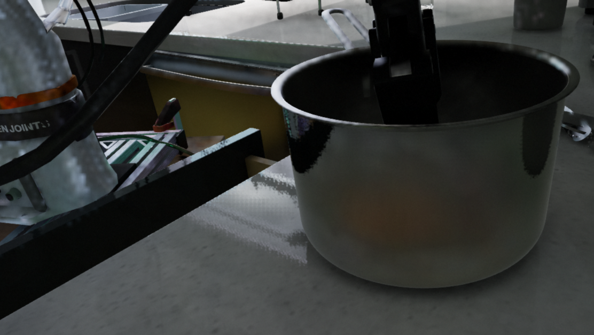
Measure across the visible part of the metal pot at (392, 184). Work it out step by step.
Actual size ≈ 14.5 cm
Opposite edges: (285, 130), (551, 185)
Size in pixels = sqrt((551 - 285)^2 + (185 - 130)^2) = 272 px
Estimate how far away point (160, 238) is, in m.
0.345
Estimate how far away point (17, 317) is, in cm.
28.2
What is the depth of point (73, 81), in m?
0.653
